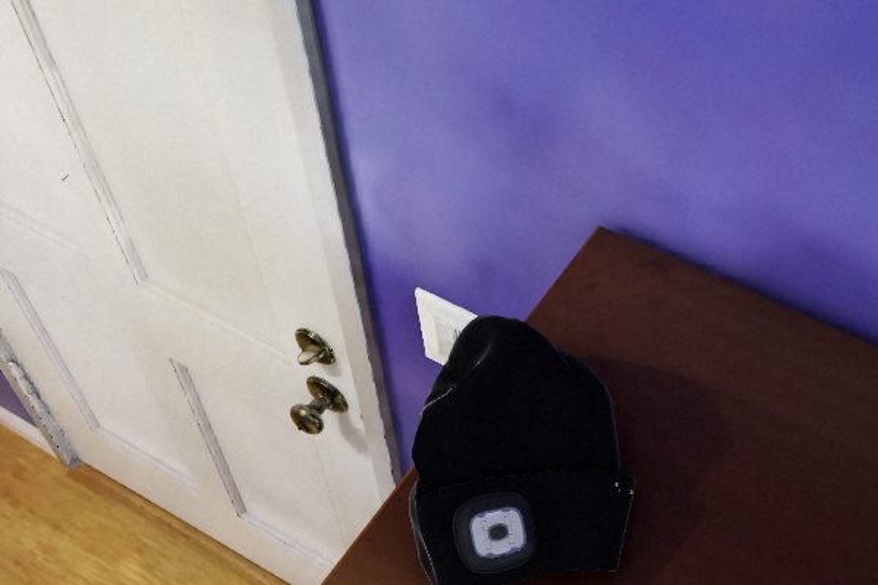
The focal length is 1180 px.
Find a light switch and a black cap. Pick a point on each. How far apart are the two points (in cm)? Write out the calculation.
Light switch: pixel (431, 308), depth ≈ 129.0 cm
Black cap: pixel (475, 502), depth ≈ 79.0 cm
Difference in the image plane ≈ 17.7 cm
Depth difference = 129.0 - 79.0 = 50.0 cm
Total distance = √(difference in the image plane² + depth difference²) = √(17.7² + 50.0²) = 53.0 cm
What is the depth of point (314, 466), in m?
1.898
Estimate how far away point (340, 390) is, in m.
1.599
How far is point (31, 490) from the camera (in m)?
2.562
